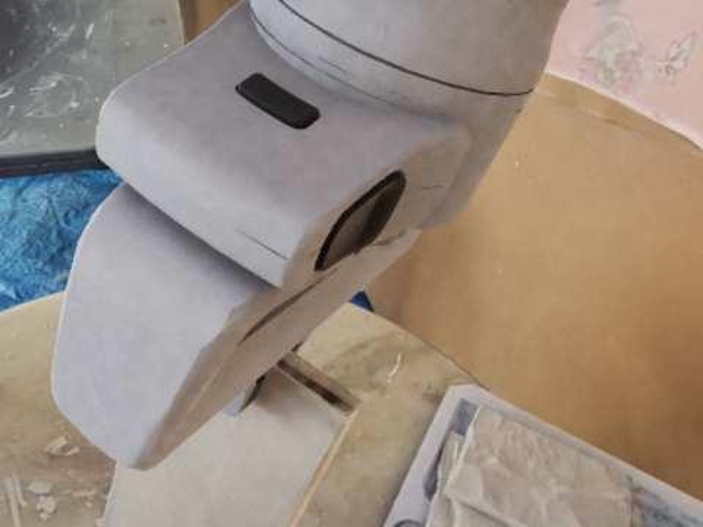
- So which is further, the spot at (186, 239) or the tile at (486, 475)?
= tile at (486, 475)
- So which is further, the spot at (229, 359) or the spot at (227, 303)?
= spot at (229, 359)
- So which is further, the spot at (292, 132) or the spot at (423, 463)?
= spot at (423, 463)
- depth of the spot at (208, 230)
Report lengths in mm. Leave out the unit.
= 151
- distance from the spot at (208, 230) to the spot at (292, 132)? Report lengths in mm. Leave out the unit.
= 31
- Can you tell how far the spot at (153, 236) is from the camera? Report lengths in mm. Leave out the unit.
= 163
